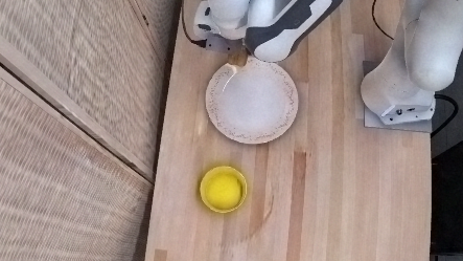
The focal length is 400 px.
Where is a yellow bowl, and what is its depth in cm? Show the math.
Position in the image: (224, 183)
Opposite edges: (207, 173), (239, 205)
Apparent span = √((239 - 207)² + (205 - 173)²) = 45 px
Physical span ≈ 11.9 cm
Depth = focal length × physical span / apparent span = 400 × 11.9 / 45 = 105.8 cm
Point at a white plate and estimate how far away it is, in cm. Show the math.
Position in the image: (250, 113)
Opposite edges: (206, 100), (297, 100)
Apparent span = 297 - 206 = 91 px
Physical span ≈ 25.2 cm
Depth = focal length × physical span / apparent span = 400 × 25.2 / 91 = 110.8 cm
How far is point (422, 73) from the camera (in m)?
0.672
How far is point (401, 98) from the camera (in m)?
0.920
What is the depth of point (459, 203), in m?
1.145
